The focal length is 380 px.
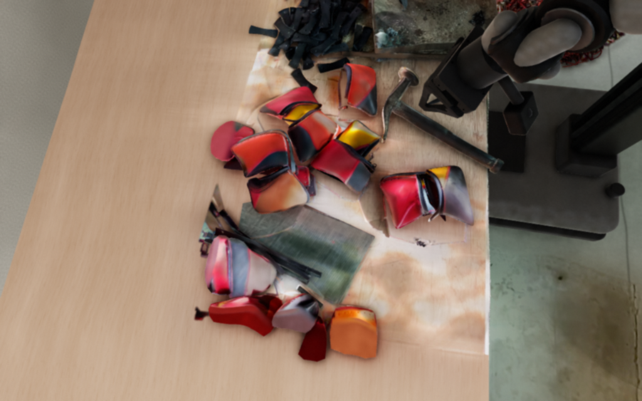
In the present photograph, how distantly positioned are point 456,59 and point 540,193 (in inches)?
33.43

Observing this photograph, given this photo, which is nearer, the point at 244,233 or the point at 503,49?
the point at 503,49

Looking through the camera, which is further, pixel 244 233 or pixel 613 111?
pixel 613 111

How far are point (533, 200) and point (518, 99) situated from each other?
784 millimetres

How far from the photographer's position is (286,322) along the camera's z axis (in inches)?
23.35

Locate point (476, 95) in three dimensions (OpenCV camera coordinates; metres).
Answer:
(0.197, -0.133, 0.482)

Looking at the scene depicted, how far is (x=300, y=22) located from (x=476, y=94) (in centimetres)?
42.1

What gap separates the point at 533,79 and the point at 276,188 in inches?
15.03

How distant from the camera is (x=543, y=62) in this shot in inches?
14.38

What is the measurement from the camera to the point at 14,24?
3.647 ft

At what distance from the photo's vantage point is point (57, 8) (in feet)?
4.110

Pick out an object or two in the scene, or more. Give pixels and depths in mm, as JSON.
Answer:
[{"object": "dark red block", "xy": [311, 346], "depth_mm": 591}, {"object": "long black strips", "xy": [256, 247], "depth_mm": 638}, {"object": "multicoloured pouch", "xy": [411, 189], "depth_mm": 603}]

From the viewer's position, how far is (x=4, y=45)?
3.565 feet

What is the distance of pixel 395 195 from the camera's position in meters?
0.617

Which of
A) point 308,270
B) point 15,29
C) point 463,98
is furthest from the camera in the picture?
point 15,29

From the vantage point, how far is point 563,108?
1.216 meters

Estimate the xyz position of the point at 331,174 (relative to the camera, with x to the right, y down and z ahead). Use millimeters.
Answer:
(19, -44, 651)

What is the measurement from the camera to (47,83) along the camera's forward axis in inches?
48.72
